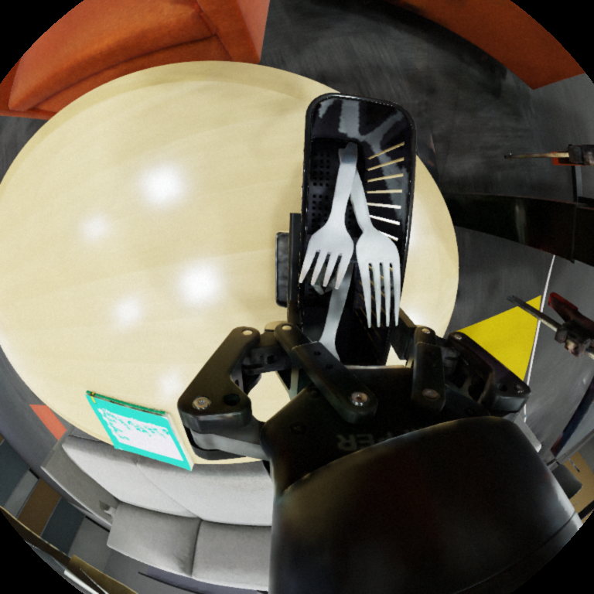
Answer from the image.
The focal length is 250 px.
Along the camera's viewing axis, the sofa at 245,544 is 79.2 cm out.
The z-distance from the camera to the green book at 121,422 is 40.7 cm.
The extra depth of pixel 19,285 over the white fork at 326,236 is 16.2 cm.
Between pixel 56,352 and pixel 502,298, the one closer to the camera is pixel 56,352.
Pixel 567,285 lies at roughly 84.0 cm from the camera.
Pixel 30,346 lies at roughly 37.1 cm from the camera.
